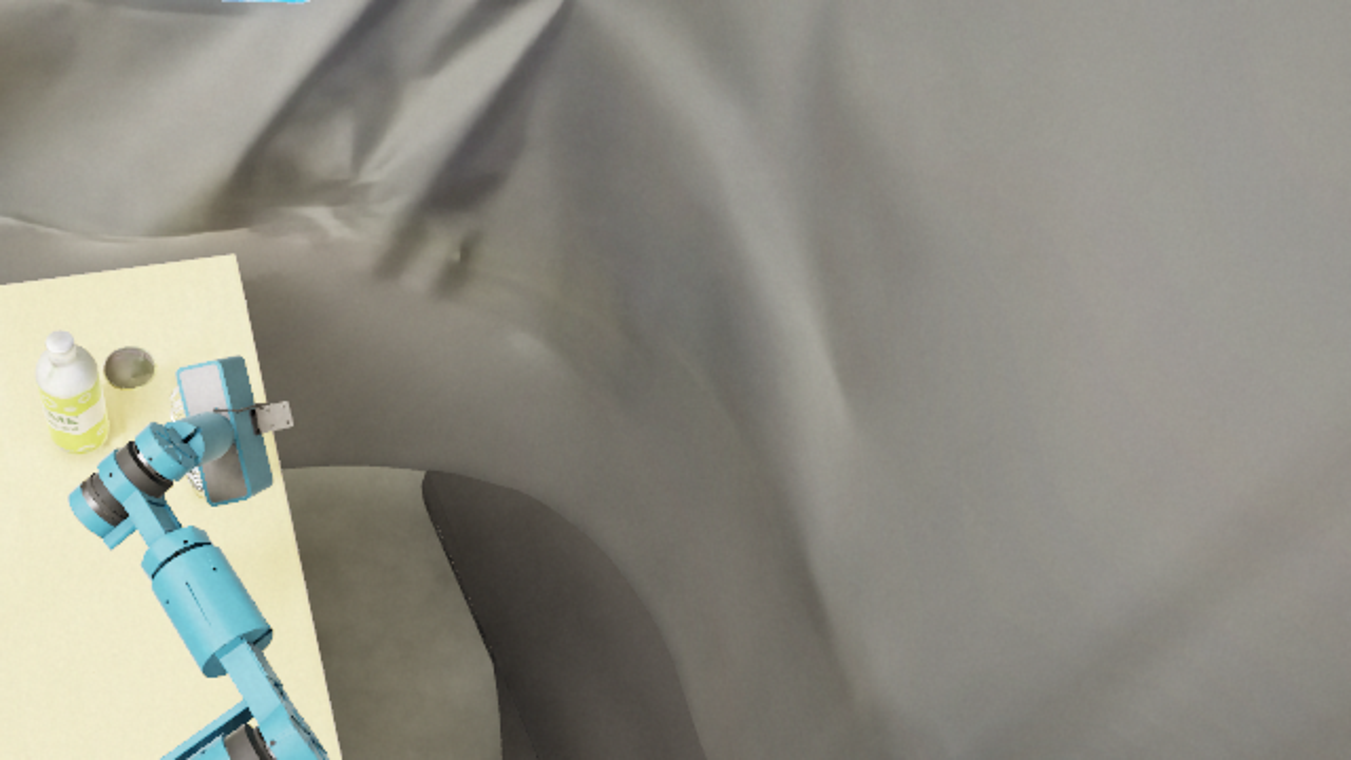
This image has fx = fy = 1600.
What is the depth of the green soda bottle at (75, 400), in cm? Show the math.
Physical size: about 6.6 cm
Edges: (42, 407), (103, 395)
Apparent size = sqrt((103 - 42)^2 + (407 - 395)^2) = 62 px
Distance = focal length * physical size / apparent size = 1600 * 6.6 / 62 = 170.3 cm
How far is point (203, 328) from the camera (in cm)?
197.0
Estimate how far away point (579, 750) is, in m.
2.53
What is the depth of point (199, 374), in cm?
157.9
